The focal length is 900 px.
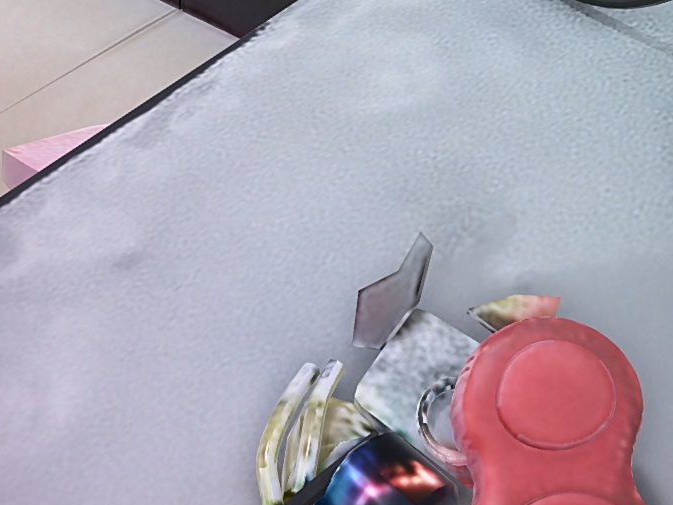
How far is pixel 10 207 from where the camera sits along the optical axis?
0.20 meters

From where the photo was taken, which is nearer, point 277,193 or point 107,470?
point 107,470

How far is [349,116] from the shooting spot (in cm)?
23.1

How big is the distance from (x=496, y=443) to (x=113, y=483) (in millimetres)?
67

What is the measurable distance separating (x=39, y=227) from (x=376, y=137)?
83mm

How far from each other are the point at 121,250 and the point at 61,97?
2.811ft

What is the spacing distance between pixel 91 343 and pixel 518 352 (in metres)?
0.09

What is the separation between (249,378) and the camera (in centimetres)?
17.4

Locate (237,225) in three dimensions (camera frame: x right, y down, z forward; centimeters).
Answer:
(-2.2, -0.6, 20.3)

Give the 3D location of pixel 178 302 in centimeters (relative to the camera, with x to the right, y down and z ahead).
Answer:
(-3.3, 1.0, 18.7)

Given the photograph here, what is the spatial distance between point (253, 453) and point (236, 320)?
3.1cm

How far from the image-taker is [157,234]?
200 mm

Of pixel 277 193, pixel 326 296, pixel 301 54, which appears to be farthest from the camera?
pixel 301 54

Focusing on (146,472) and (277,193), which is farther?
(277,193)

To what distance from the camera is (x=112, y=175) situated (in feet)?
0.70

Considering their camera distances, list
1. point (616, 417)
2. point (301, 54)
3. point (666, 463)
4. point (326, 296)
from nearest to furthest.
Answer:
point (616, 417), point (666, 463), point (326, 296), point (301, 54)

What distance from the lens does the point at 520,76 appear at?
0.24 metres

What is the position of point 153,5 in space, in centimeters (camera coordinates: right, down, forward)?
(-23.0, -31.0, 113.2)

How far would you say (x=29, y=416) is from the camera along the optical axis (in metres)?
0.17

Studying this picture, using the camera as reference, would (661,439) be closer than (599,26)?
Yes

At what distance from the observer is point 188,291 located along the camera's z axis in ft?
0.62

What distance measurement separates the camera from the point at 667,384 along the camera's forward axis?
0.17 metres
